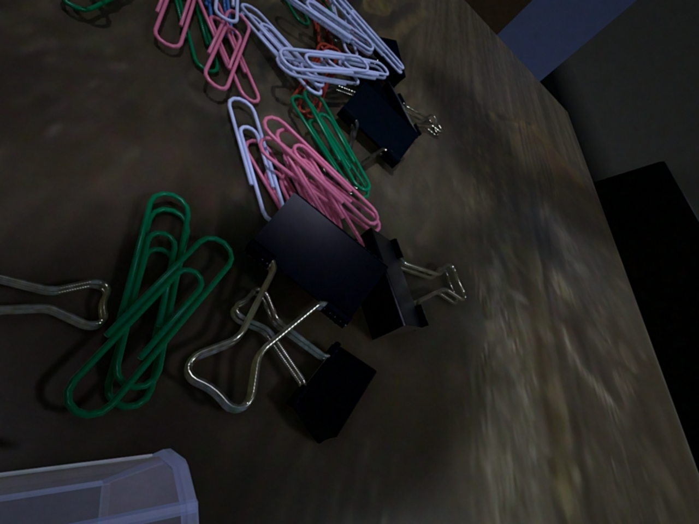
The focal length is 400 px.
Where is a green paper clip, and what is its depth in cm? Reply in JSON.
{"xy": [110, 405], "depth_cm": 7.0}
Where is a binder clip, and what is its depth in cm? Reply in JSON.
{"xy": [65, 315], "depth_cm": 7.3}
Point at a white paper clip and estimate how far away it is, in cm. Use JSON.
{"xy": [376, 38], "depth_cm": 19.2}
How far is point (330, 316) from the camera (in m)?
0.10
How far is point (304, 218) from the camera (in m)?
0.10
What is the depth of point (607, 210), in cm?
81.3
